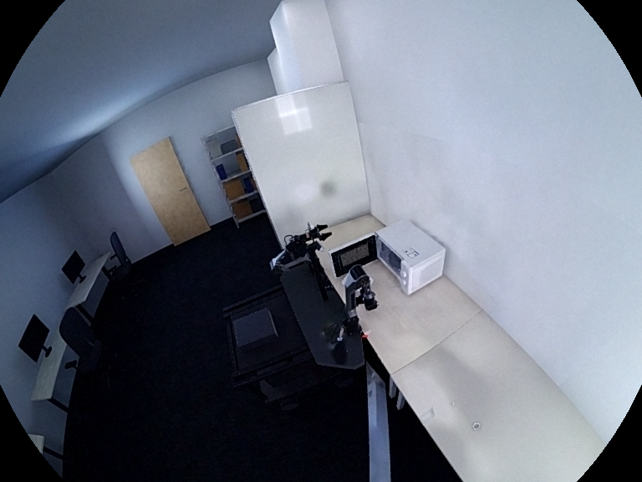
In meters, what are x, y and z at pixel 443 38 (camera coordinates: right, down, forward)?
(0.541, -0.896, 0.705)

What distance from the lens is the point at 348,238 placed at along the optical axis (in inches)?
82.34

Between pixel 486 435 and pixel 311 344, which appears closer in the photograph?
pixel 486 435

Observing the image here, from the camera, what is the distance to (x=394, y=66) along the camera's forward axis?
3.585ft

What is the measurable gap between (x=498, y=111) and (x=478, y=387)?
4.126ft

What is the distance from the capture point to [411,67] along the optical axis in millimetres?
987

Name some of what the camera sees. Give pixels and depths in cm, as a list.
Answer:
- white microwave (427, 261): 134.2 cm

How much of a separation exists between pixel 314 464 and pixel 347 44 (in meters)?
3.078

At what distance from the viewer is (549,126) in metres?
0.501

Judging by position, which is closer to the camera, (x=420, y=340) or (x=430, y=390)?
(x=430, y=390)

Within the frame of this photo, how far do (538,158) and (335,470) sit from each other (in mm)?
2150

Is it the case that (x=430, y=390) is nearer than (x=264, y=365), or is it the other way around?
(x=430, y=390)

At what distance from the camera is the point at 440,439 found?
2.420ft

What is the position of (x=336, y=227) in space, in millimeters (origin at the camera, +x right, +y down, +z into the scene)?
(146, -130, 2277)

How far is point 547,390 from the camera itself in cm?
67.4

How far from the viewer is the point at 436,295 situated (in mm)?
1401

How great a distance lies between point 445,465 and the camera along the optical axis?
100.1 centimetres

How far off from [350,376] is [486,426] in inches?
46.23
